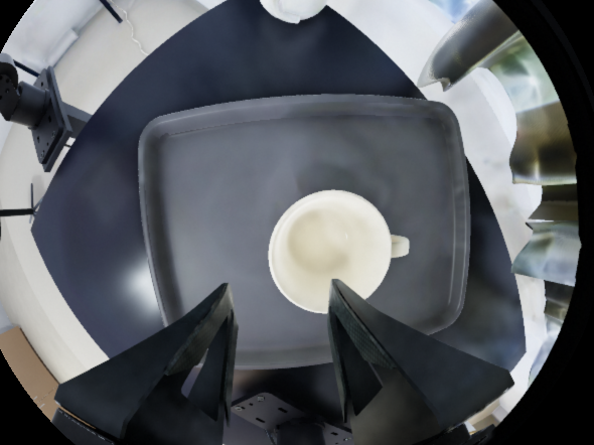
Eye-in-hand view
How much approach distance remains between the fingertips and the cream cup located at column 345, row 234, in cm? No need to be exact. 11 centimeters
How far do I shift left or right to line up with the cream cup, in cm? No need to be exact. 6 centimeters right
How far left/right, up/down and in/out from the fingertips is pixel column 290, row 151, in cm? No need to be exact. 1 centimeter right, then 4 centimeters up, then 14 centimeters forward
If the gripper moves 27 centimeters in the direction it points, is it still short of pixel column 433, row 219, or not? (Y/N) N
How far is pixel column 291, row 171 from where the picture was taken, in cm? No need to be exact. 21 centimeters
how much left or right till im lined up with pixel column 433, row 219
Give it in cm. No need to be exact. 18 centimeters right
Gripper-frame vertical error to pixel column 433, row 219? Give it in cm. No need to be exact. 3 centimeters down
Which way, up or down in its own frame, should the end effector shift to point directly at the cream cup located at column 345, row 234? down
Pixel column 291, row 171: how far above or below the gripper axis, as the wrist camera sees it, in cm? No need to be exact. 2 centimeters up
